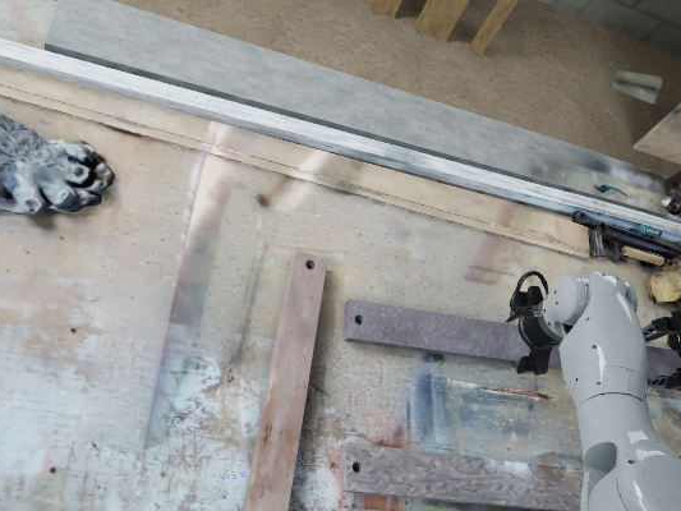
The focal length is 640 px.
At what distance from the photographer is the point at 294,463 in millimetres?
925

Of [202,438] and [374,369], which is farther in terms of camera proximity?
[374,369]

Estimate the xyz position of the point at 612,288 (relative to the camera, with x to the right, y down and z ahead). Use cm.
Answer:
(37.3, 4.5, 88.7)

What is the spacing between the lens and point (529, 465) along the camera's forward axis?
42.76 inches

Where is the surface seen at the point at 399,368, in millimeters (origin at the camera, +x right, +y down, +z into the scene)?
(99, 192, 1086)

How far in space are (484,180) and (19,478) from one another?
0.96 metres

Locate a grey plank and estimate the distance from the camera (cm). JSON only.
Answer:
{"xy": [397, 325], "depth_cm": 109.6}

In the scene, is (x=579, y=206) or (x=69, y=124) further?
(x=579, y=206)

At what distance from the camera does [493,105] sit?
8.478ft

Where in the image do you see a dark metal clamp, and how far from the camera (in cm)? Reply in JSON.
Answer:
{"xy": [610, 248], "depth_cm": 139.9}

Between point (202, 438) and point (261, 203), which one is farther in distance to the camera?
point (261, 203)

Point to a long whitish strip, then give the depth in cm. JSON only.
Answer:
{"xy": [298, 130], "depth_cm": 117.0}

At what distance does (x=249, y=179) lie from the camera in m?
1.12

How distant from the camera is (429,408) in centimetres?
107.9

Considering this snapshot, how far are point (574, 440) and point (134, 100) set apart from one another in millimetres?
983

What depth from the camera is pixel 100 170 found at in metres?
0.99

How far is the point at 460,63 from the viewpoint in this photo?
2.61 metres

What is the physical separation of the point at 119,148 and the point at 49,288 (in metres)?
0.27

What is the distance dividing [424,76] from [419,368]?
1.67 metres

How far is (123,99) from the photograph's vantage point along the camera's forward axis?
1.08m
